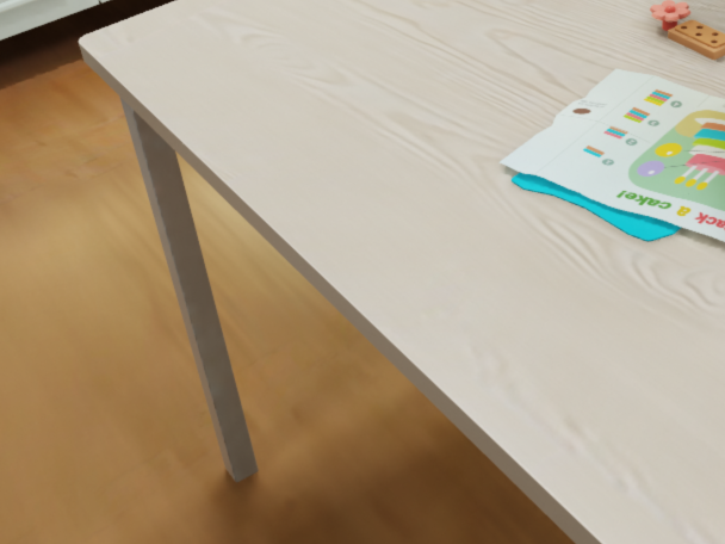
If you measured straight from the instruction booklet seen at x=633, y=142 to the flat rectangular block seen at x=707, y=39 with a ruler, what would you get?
181mm
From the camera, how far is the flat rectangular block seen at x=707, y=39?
1148mm
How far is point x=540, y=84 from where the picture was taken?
1149mm
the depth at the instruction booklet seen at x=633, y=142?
1040mm
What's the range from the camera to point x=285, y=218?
1025mm
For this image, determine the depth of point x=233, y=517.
1736mm
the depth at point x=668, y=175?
993mm
